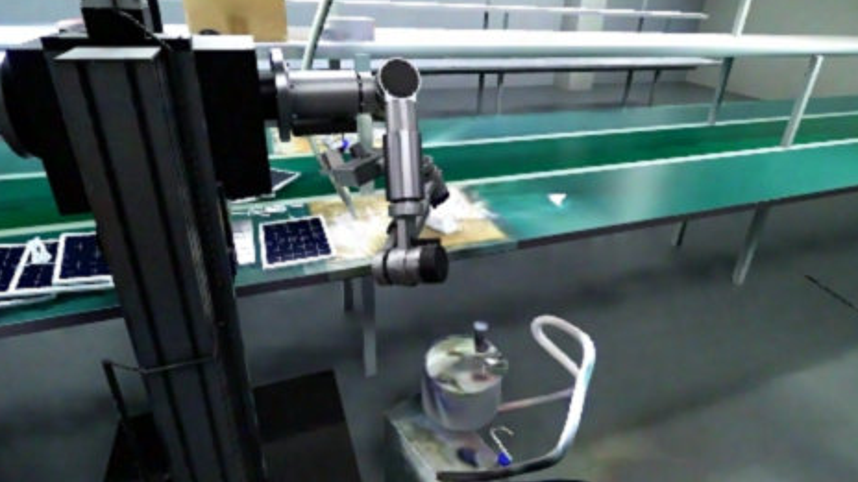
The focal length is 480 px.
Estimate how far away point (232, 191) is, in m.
0.756
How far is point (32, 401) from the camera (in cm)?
156.2
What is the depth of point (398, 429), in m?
1.183
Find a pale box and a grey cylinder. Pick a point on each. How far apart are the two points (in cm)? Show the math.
Pale box: at (346, 28), depth ≈ 130.6 cm
Grey cylinder: at (459, 397), depth ≈ 109.5 cm
Gap in the image plane ≈ 97.8 cm
Depth gap = 130.6 − 109.5 = 21.1 cm
Distance = √(gap in the image plane² + depth gap²) = √(97.8² + 21.1²) = 100.1 cm
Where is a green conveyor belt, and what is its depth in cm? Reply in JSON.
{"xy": [526, 154], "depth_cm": 187.2}
